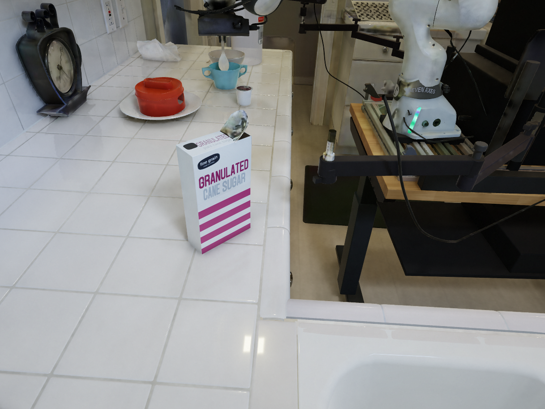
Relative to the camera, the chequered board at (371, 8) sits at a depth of 231.7 centimetres.
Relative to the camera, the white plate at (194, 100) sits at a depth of 98.4 centimetres.
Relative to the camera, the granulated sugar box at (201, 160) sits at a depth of 44.6 centimetres.
